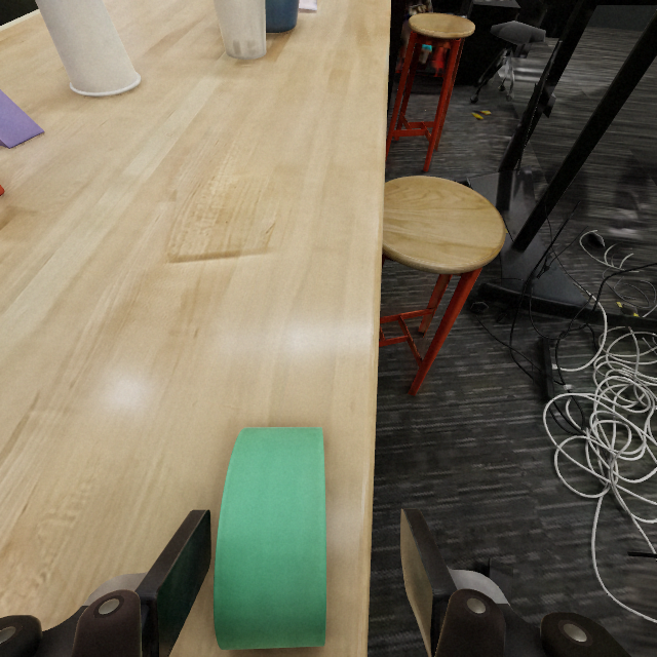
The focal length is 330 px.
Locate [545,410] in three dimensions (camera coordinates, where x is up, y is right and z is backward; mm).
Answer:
(-286, 760, -1137)

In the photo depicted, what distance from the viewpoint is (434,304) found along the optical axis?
1.199 meters

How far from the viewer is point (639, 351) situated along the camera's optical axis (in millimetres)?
1312

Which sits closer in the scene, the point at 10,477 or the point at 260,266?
the point at 10,477

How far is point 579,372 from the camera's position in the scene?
50.68 inches

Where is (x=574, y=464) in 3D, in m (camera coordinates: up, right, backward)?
(-0.456, 0.824, -1.090)

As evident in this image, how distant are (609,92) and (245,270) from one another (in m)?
1.308

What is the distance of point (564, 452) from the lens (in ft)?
3.559

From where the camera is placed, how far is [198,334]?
20.0cm

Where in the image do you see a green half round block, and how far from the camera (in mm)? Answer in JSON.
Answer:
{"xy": [266, 559], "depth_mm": 107}

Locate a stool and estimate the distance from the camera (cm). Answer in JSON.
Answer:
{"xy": [432, 232], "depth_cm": 72.7}

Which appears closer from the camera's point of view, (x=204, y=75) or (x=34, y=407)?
(x=34, y=407)

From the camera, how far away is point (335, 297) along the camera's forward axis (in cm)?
22.0

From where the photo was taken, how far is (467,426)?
45.29 inches

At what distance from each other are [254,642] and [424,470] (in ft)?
3.522

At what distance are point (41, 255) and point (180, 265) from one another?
0.100 m

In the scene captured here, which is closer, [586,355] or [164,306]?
[164,306]

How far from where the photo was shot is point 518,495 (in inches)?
40.63

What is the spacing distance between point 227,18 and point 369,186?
33.8 centimetres
